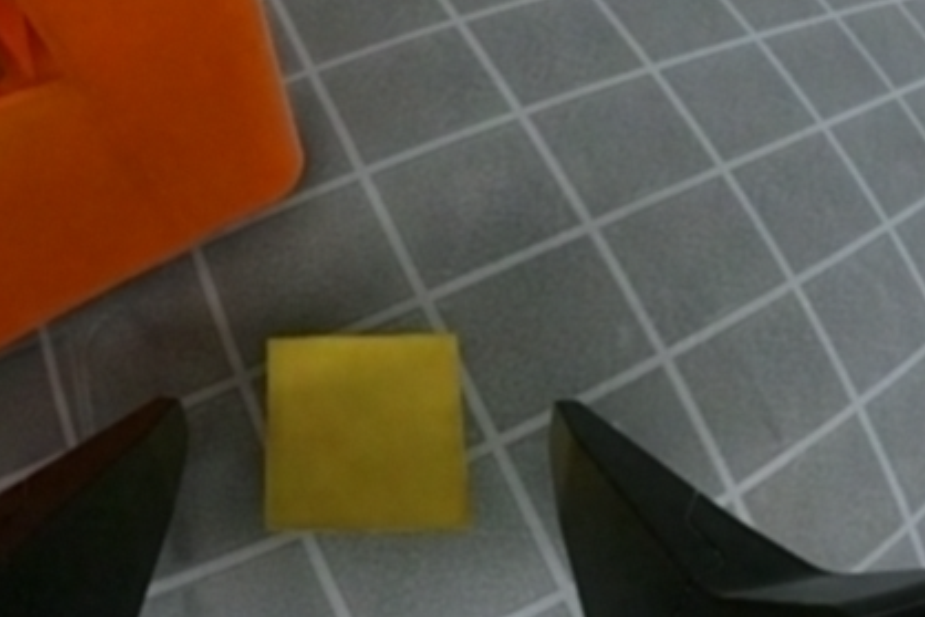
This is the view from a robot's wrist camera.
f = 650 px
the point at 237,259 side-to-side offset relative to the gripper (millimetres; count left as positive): 36
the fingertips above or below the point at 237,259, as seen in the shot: below
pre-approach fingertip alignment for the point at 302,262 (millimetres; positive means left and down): (19, -8)
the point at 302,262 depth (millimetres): 161
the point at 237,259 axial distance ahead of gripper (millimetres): 59
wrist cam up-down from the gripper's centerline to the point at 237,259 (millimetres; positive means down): -9
